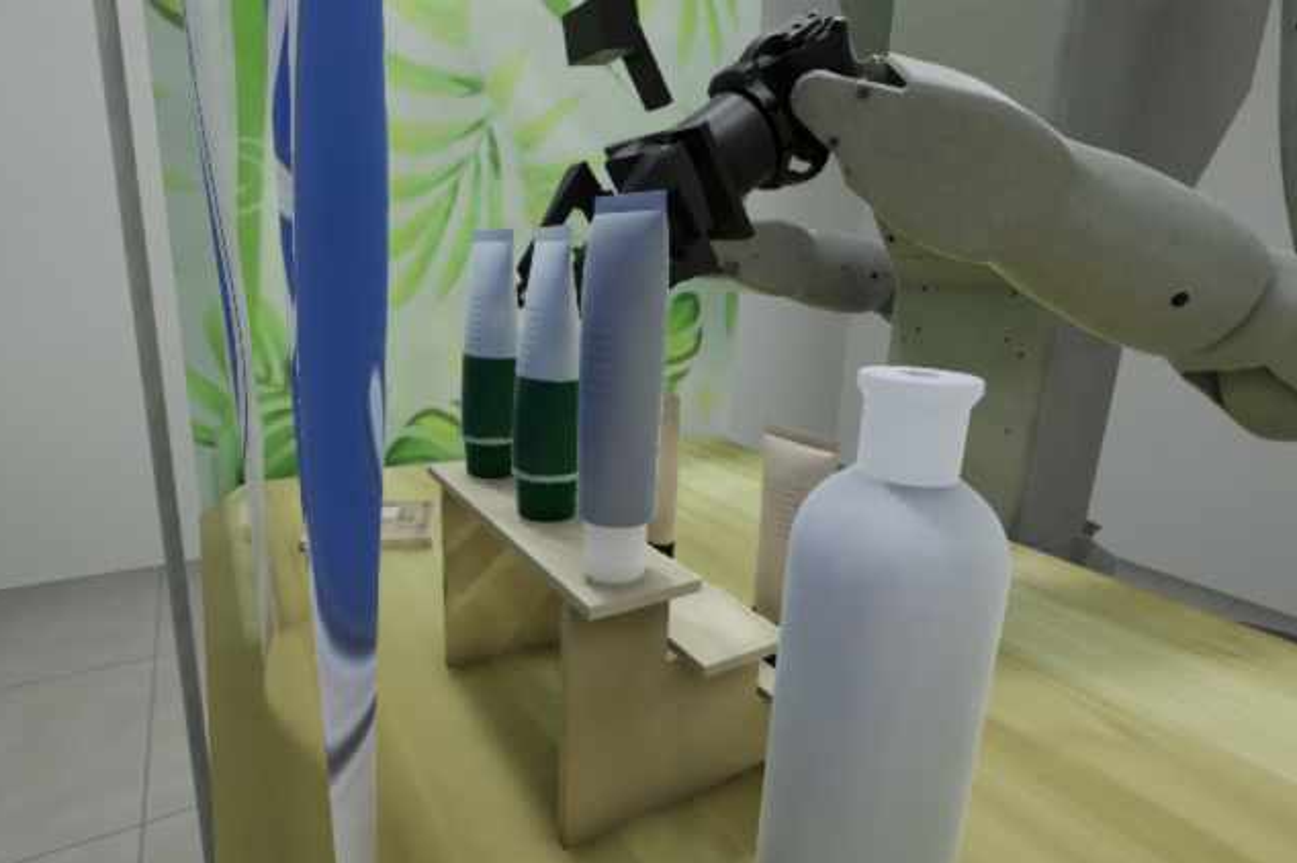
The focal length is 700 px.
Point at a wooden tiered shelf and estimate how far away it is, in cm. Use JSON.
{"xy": [674, 718], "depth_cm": 30.1}
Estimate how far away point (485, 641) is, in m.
0.42
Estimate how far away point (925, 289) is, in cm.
76.5
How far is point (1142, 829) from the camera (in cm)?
31.1
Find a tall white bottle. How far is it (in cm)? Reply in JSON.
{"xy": [841, 751], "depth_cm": 19.7}
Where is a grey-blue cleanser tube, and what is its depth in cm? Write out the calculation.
Location: (616, 446)
Opposite edges: (613, 527), (630, 194)
Apparent size = √((630 - 613)² + (527 - 194)²) = 333 px
Real size ≈ 11.4 cm
Distance from the camera = focal length · real size / apparent size = 700 · 11.4 / 333 = 24.0 cm
